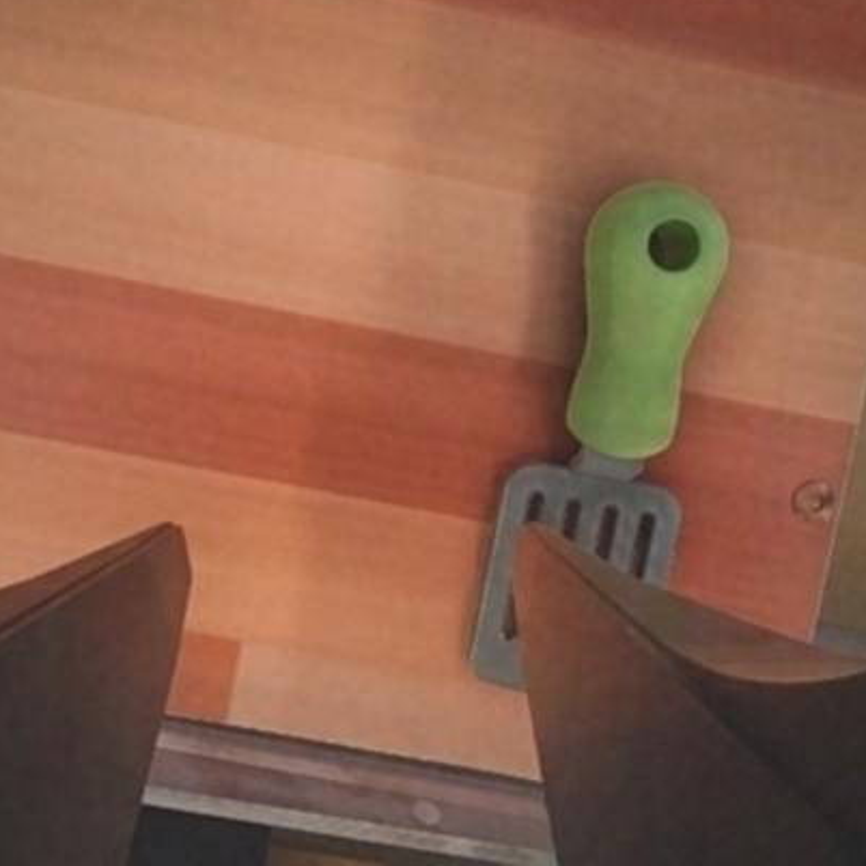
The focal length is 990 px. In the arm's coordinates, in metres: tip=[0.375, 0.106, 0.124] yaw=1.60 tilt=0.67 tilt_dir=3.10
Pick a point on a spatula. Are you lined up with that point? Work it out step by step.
Spatula: at (636, 315)
Where the gripper would land if lowered vertically: (349, 491)
Error right in the picture: about 0.047 m
Error up in the picture: about 0.032 m
Picture right, in the arm's axes = (cos(yaw), sin(yaw)) = (cos(1.60), sin(1.60)) = (-0.029, 1.000)
Picture up, in the arm's axes = (-sin(yaw), cos(yaw)) = (-1.000, -0.029)
Move = error right * picture right + error up * picture up = 0.047 * (-0.029, 1.000) + 0.032 * (-1.000, -0.029) = (-0.033, 0.046) m
New position = tip + move = (0.375, 0.106) + (-0.033, 0.046) = (0.342, 0.152) m
Distance to move = sqrt((-0.033)^2 + 0.046^2) = 0.057 m
Lined up (within 0.02 m)? 0.057 >= 0.02, so no
